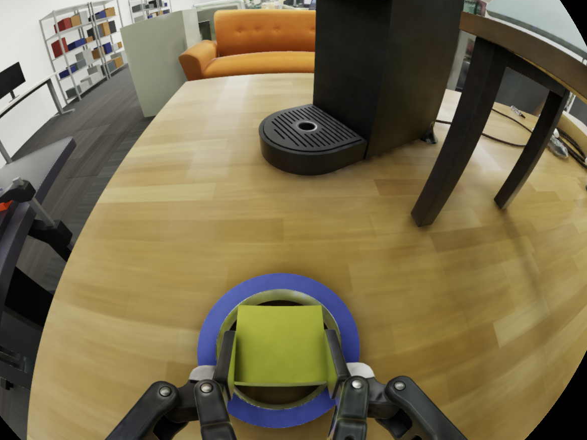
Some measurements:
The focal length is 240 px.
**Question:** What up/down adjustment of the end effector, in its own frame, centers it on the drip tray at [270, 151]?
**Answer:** 10.4 centimeters up

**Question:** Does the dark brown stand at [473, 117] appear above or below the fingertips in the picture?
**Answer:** above

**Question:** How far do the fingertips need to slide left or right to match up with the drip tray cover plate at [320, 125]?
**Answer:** 5.5 centimeters right

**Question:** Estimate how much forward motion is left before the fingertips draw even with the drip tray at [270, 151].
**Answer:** 16.1 centimeters

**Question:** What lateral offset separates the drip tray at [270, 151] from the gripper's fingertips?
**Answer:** 0.7 centimeters left

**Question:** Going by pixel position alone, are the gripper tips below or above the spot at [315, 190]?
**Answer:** below

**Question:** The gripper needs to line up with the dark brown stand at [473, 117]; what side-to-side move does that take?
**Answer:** 13.4 centimeters right

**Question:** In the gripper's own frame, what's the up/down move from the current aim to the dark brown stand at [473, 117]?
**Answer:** 13.8 centimeters up

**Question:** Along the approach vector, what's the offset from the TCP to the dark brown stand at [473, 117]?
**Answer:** 2.2 centimeters

